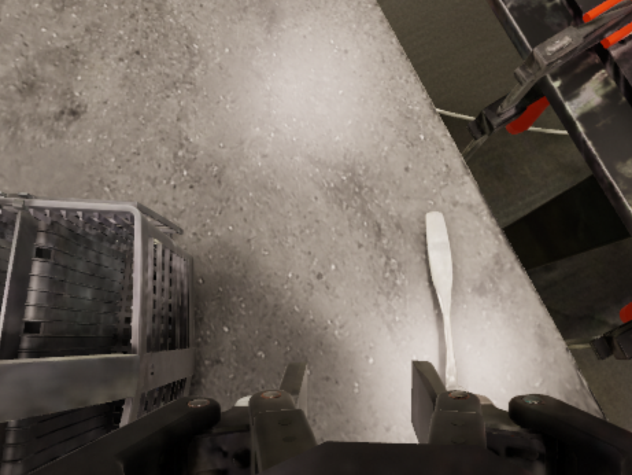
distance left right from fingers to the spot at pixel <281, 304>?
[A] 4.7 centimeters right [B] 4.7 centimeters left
B

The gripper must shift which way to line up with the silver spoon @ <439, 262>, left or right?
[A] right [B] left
A

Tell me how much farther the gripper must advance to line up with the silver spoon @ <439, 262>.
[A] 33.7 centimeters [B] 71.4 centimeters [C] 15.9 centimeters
C

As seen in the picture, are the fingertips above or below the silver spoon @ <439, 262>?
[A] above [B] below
B

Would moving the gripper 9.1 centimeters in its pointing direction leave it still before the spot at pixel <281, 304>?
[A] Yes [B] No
A

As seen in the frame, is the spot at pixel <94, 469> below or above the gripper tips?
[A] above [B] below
B

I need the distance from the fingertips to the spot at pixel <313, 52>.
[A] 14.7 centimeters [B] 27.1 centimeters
B

